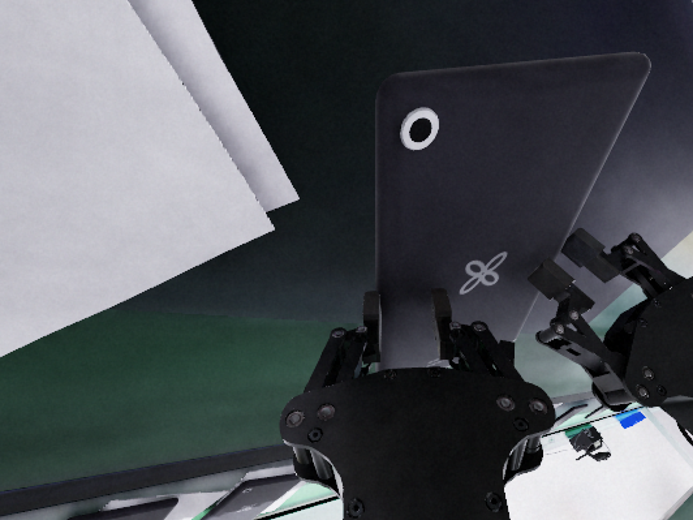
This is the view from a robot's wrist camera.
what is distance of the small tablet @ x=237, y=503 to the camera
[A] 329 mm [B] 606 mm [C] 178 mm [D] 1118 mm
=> [B]
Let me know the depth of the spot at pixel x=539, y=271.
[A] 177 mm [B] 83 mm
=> [A]
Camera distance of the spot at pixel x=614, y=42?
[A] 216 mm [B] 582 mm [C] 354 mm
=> [A]
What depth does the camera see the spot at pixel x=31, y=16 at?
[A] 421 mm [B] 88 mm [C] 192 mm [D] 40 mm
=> [B]
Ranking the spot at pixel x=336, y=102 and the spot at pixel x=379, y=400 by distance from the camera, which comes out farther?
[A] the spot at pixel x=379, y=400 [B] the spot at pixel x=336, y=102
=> [B]
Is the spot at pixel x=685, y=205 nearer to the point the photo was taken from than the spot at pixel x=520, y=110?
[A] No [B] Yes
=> [A]
